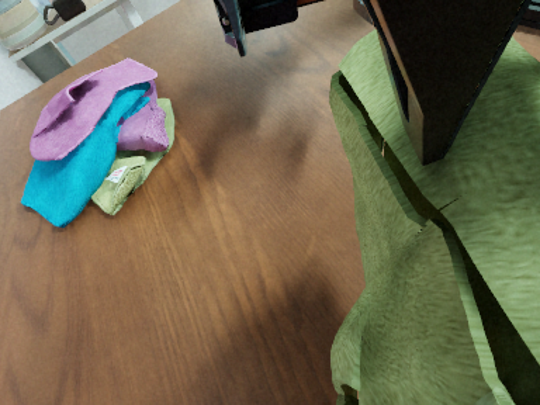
Distance from the purple cloth at 89,99 to the blue cloth at 51,182? (in centimeters) Digits only. 13.3
Camera-to-blue cloth at 51,182 range? (in centimeters) Digits only. 46.1
Check which of point 296,66 and the round container at 27,9 is farther from the camera. round container at 27,9
Quick one: depth of the purple cloth at 89,99? (in centimeters) Digits only. 46.1
What distance separates point 227,117 from the camera? (in centimeters) Digits only. 46.9
Which of point 21,319 and point 24,159 is at the front, depth-wise? point 21,319
What's the camera's distance to point 281,104? (in centimeters) Digits only. 44.8
Estimate the distance between the camera and point 363,376. (in centimeters) Digits only. 11.2
